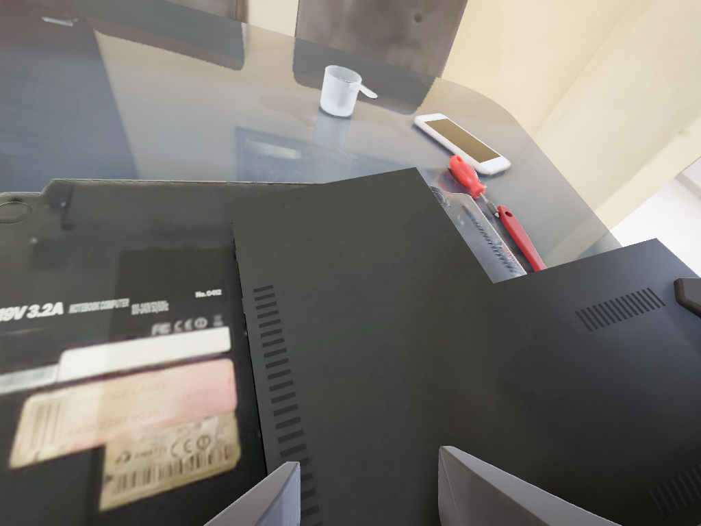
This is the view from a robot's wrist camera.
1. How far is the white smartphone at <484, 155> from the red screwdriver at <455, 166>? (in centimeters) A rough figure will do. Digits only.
9
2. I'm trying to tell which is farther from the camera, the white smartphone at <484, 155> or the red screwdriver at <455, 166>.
white smartphone
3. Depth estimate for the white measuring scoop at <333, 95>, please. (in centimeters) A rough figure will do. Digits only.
40
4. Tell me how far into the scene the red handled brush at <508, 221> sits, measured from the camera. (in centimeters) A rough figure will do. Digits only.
35
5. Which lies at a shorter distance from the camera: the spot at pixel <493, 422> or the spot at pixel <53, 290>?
spot at pixel <493, 422>
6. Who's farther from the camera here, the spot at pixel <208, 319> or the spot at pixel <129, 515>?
spot at pixel <208, 319>
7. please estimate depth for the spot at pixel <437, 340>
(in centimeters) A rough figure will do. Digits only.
12
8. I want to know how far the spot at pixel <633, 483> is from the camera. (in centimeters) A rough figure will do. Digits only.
10
